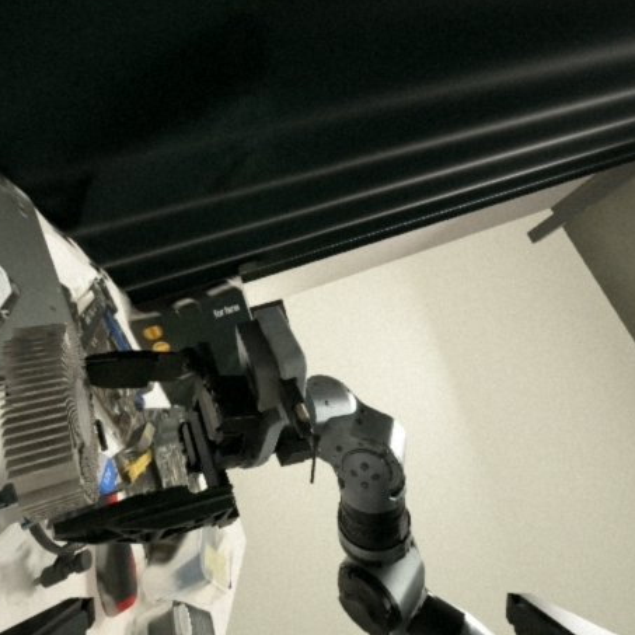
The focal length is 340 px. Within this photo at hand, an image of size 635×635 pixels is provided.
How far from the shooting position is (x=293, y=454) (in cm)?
22.8

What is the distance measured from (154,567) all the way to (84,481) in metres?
0.346

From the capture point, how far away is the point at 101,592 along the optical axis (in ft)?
0.971

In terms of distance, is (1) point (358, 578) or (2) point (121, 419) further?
(2) point (121, 419)

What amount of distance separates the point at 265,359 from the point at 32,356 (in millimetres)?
97

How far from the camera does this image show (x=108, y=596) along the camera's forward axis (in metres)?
0.294

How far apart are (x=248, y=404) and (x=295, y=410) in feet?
0.161

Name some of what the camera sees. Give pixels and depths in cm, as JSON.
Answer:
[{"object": "silver round finned heatsink", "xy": [53, 360], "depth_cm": 13.3}, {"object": "black cpu cooler fan", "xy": [67, 558], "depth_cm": 24.8}, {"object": "red handled screwdriver", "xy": [114, 582], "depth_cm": 29.9}]

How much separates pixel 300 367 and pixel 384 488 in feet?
0.489

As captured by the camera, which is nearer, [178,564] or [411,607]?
[411,607]

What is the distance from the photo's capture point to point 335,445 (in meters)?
0.265

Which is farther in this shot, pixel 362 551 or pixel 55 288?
pixel 55 288

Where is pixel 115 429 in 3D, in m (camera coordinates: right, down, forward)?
(-0.266, 0.149, 0.437)

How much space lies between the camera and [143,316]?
669mm

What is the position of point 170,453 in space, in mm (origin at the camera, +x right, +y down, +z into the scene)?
(-258, 239, 580)

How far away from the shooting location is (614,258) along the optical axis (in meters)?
1.488

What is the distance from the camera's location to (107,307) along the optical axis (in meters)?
0.561

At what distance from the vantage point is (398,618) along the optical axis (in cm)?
28.1
